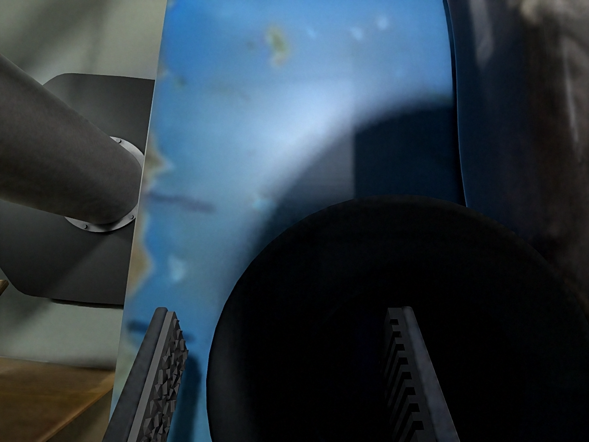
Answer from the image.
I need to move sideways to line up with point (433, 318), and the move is 0.07 m right.
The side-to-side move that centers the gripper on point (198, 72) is 0.05 m left.
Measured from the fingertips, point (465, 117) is 0.14 m away.
